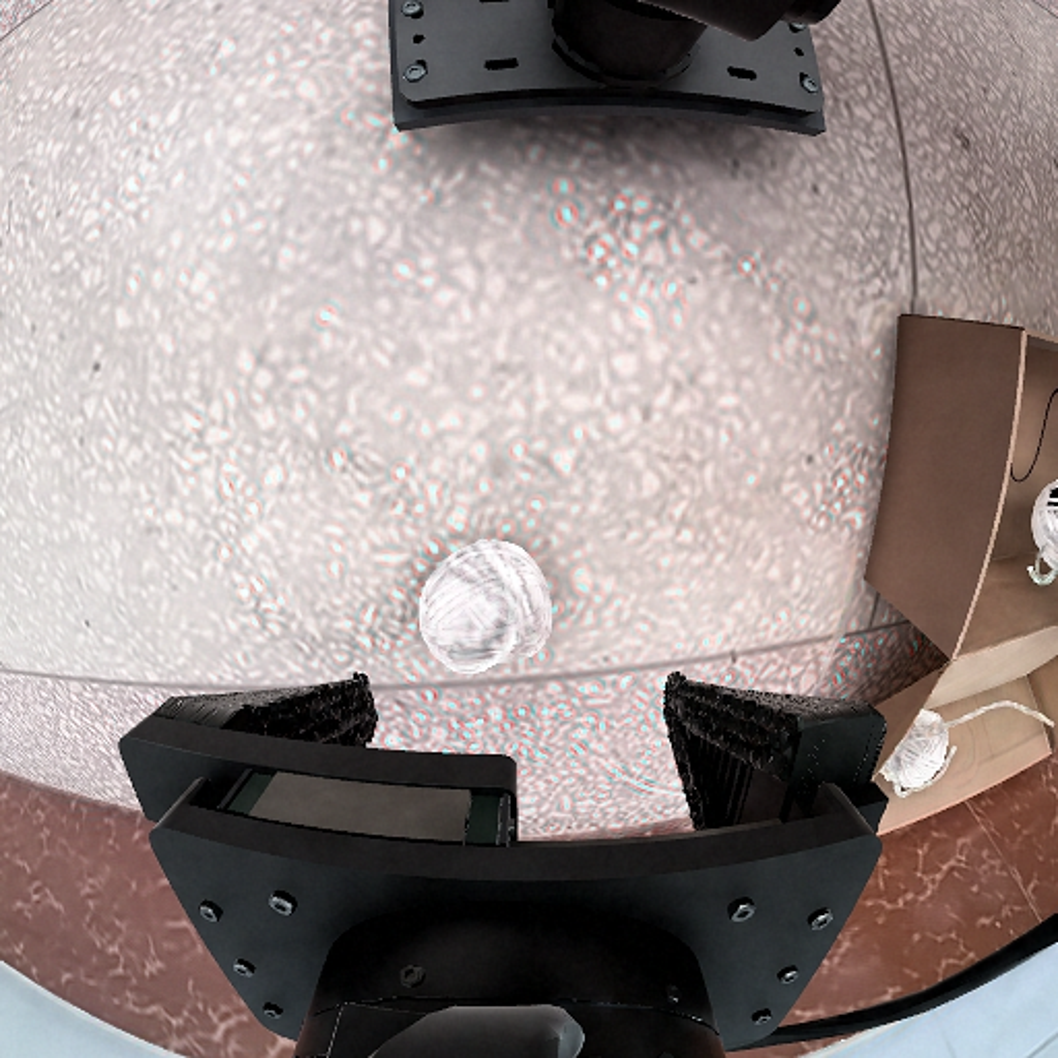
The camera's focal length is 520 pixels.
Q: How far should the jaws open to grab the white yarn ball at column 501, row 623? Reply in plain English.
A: The white yarn ball at column 501, row 623 measures 7 centimeters across.
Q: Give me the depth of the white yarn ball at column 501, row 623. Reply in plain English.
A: The white yarn ball at column 501, row 623 is at a depth of 25 centimeters.
